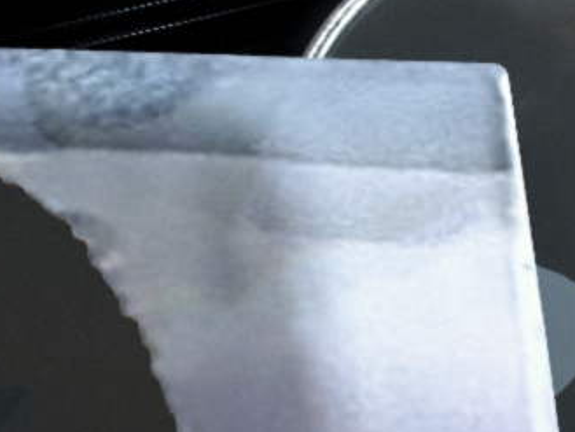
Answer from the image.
Between pixel [151, 334] and pixel [25, 44], which is at greater depth?
A) pixel [151, 334] B) pixel [25, 44]
-> B
For this image, is pixel [140, 186] less than 20 cm away from the camera?
A) Yes B) No
-> A
how far away is pixel [404, 420] from the camera in this shot
A) 24.1 cm B) 41.8 cm C) 13.9 cm D) 8.0 cm
-> D
what depth is pixel [215, 291] at
A) 41.6 cm B) 24.6 cm C) 14.5 cm D) 8.6 cm
-> D
